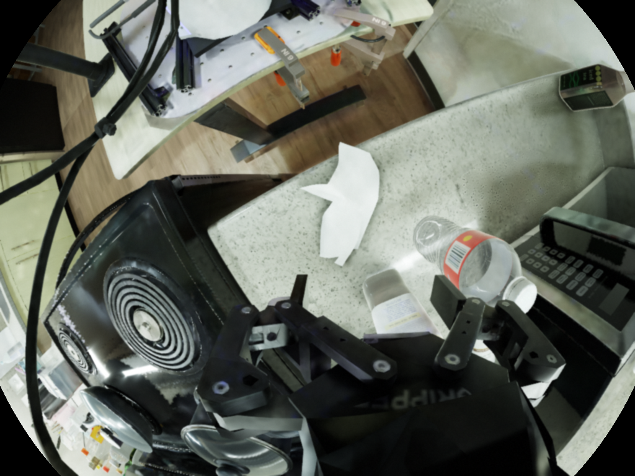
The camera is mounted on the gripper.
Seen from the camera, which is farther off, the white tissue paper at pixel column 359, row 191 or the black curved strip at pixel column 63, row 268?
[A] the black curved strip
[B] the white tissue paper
[A] the black curved strip

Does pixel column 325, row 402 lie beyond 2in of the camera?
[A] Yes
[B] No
[A] Yes

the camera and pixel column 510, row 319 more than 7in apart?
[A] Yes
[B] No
[B] No

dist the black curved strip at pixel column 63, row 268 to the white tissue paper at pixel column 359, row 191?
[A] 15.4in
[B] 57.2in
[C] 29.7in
[C] 29.7in

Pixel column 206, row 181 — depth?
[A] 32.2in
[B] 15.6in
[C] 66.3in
[B] 15.6in

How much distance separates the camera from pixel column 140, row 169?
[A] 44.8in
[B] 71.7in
[A] 44.8in

